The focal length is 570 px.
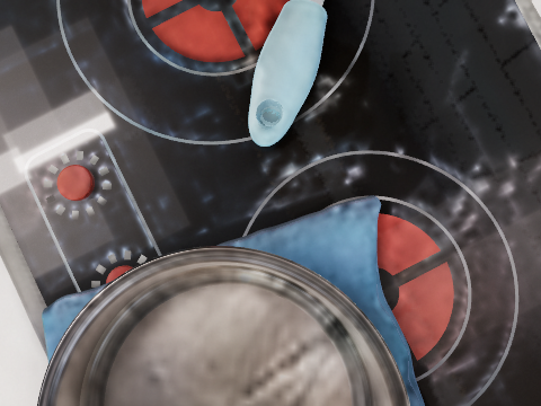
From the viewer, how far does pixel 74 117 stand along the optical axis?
7.36 inches

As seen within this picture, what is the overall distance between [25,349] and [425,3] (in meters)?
0.175

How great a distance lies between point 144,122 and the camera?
7.37 inches

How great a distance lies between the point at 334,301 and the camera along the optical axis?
149 mm

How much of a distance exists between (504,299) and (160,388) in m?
0.111

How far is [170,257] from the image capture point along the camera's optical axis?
149mm

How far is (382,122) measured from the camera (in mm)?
188

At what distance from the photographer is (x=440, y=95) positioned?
7.46 inches

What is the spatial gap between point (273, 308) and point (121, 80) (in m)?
0.090

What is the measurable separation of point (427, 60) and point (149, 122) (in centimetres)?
9.5

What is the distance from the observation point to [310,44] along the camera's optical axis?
18.2cm

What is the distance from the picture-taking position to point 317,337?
175 millimetres

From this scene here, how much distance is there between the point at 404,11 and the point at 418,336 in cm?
10.7

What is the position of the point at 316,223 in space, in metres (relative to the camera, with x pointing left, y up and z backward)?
(-0.014, -0.007, -0.178)

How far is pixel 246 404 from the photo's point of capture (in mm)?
172

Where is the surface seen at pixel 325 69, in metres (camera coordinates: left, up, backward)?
(-0.018, 0.044, -0.190)

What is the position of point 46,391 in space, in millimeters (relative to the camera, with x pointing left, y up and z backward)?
(58, -49, -145)

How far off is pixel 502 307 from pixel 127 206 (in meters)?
0.124
